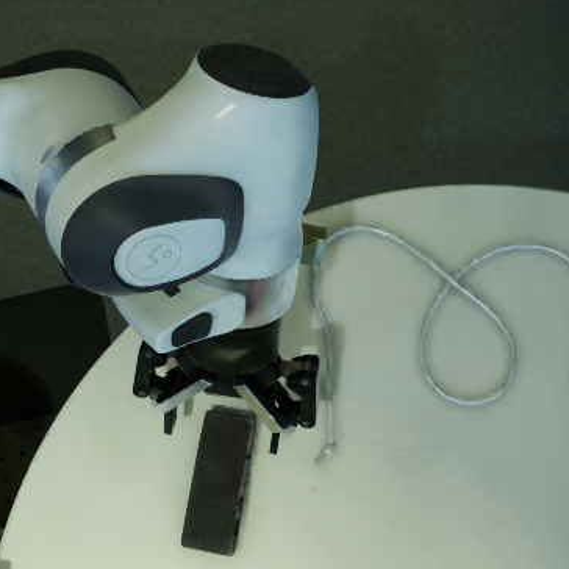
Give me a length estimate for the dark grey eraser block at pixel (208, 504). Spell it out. Thirteen centimetres.
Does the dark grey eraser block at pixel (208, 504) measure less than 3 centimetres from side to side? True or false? False.
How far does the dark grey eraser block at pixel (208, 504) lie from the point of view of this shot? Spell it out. Eighty centimetres.
